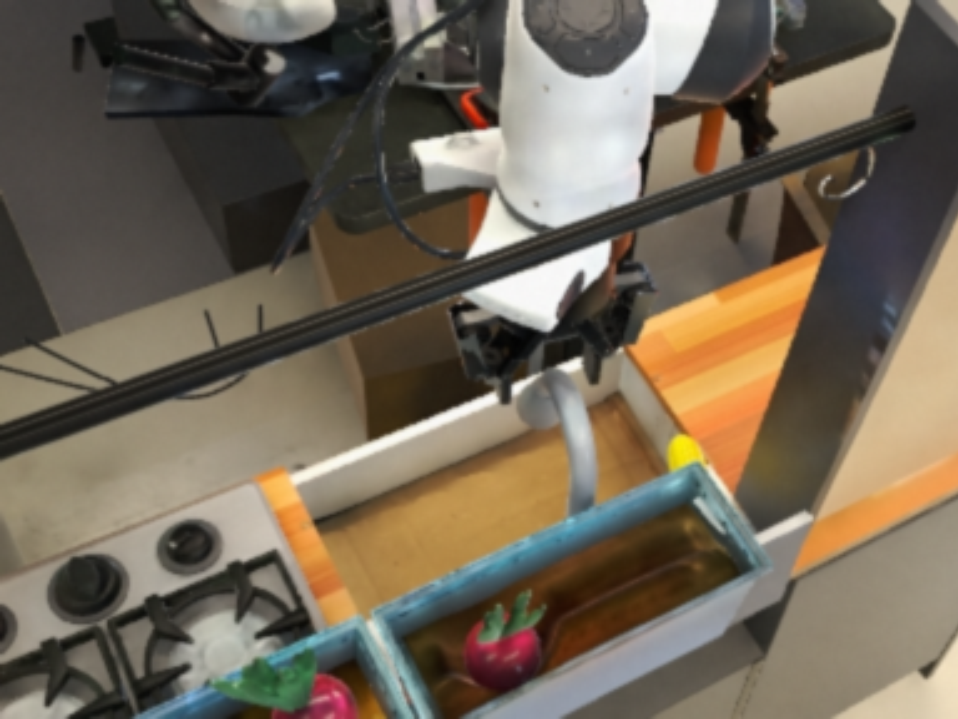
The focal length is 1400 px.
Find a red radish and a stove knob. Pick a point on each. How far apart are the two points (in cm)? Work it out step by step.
Red radish: pixel (515, 652), depth ≈ 91.8 cm
Stove knob: pixel (190, 550), depth ≈ 108.5 cm
Offset across the image ≈ 27.1 cm
Depth offset = 108.5 - 91.8 = 16.7 cm
Distance = sqrt(offset across the image^2 + depth offset^2) = sqrt(27.1^2 + 16.7^2) = 31.8 cm
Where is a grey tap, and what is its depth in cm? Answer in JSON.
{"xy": [555, 395], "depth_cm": 98.2}
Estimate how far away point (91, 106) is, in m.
2.145
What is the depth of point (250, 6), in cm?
116.5
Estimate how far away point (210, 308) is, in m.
1.949
